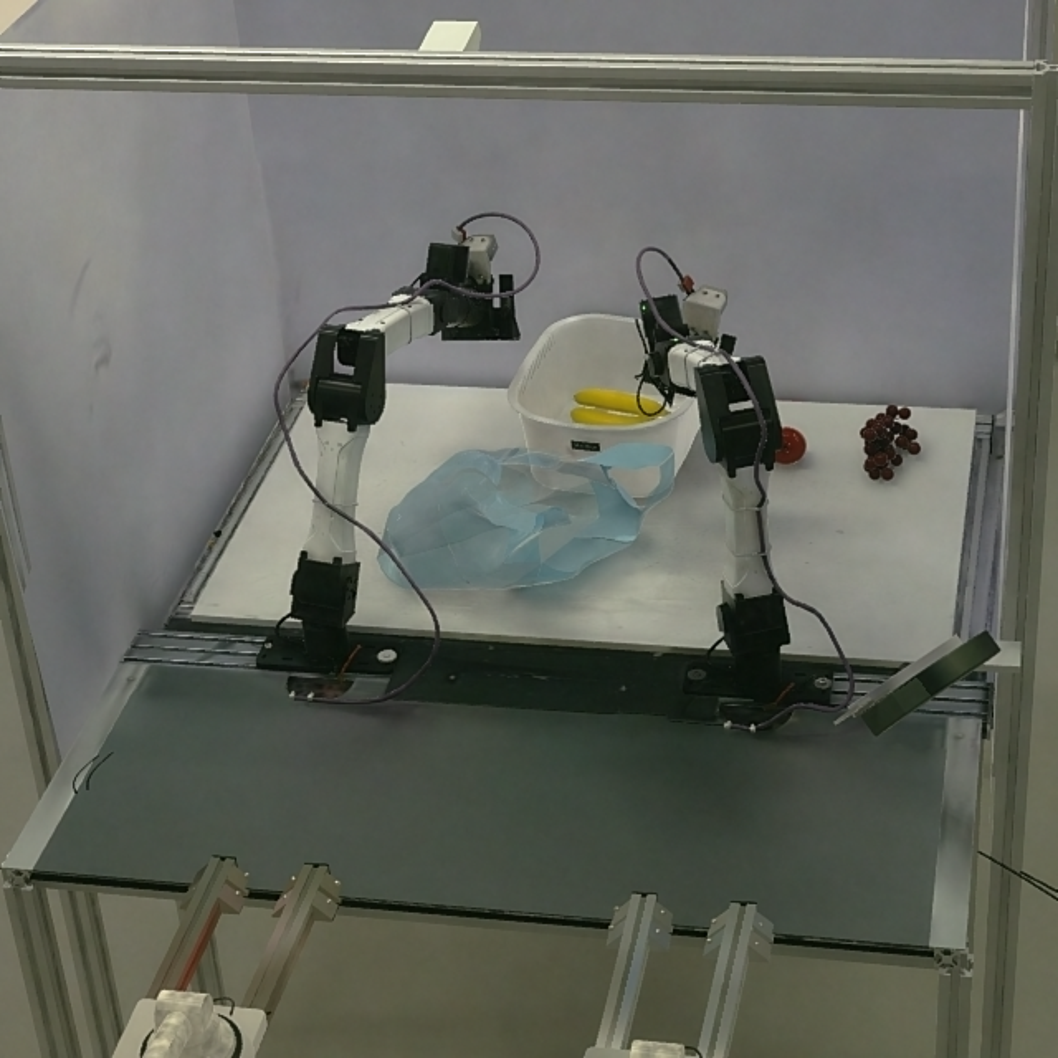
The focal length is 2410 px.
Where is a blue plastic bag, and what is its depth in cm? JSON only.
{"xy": [480, 503], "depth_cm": 339.1}
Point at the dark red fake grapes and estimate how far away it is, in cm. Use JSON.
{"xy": [880, 435], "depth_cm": 368.1}
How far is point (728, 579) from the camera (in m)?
3.20
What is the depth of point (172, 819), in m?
3.12
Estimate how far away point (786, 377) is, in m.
3.92
